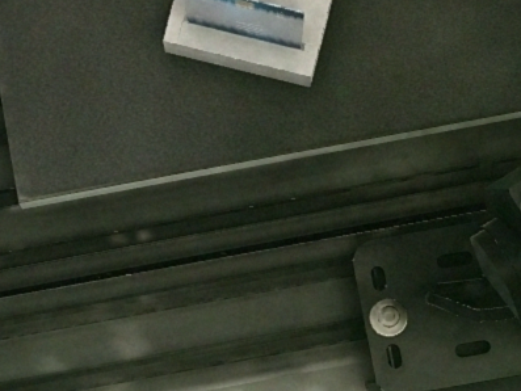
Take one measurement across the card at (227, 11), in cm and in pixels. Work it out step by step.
True span ~ 5.4 cm
Opposite edges: (185, 1), (303, 30)
Span in pixels = sqrt((303 - 185)**2 + (30 - 1)**2) = 122 px
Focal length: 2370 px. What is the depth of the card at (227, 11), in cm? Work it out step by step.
Depth = focal length * true span / span in pixels = 2370 * 5.4 / 122 = 104.9 cm
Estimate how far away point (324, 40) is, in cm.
111.1
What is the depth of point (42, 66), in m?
1.115
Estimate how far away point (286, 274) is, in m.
1.101
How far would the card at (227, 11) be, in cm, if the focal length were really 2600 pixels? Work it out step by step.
Depth = focal length * true span / span in pixels = 2600 * 5.4 / 122 = 115.1 cm
